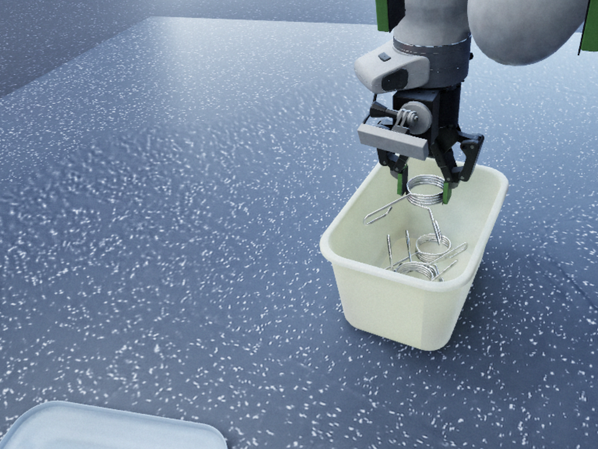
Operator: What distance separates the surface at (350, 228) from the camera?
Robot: 75.6 cm
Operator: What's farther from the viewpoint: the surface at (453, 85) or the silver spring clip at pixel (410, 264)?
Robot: the silver spring clip at pixel (410, 264)
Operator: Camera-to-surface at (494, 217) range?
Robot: 69.5 cm
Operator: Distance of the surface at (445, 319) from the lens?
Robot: 66.8 cm
